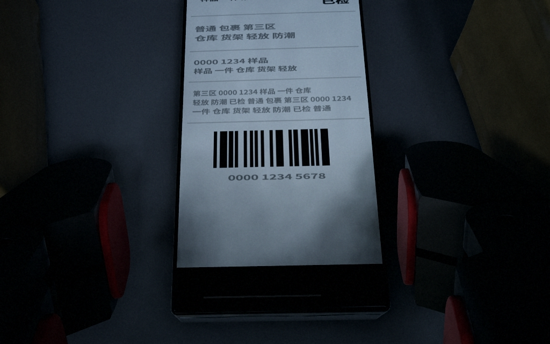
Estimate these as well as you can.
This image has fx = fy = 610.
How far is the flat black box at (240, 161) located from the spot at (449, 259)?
approx. 90 millimeters
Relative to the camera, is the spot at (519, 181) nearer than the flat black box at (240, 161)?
yes
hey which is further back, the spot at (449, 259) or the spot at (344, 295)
the spot at (344, 295)
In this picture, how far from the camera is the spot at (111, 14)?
approx. 301 millimeters
